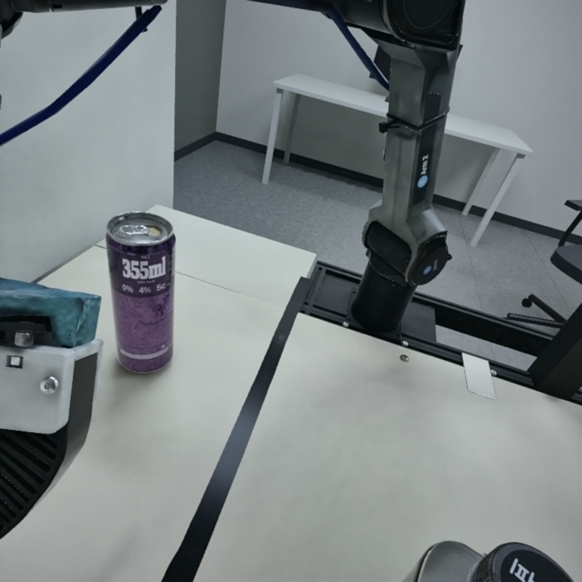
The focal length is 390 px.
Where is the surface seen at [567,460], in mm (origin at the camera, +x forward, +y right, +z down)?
(418, 298, 182)

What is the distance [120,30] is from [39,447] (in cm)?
51.9

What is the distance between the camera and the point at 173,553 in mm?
280

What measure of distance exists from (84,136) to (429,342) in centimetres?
52.6

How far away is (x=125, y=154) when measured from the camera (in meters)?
0.575

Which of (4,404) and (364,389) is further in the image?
(364,389)

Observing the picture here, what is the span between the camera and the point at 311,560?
0.965 ft

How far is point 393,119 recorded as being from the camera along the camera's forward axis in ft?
1.207

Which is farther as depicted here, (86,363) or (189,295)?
(189,295)

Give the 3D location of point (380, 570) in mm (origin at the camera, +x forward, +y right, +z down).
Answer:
(298, 69, 215)

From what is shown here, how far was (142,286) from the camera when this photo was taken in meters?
0.331

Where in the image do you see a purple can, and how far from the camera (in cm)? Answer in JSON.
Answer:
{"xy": [132, 262], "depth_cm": 31.5}

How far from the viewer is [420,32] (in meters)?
0.257

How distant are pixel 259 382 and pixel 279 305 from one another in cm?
14.0

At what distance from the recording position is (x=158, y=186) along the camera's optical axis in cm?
69.2

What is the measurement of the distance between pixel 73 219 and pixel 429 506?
528 millimetres

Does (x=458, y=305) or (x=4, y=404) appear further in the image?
(x=458, y=305)

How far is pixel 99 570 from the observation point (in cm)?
26.4
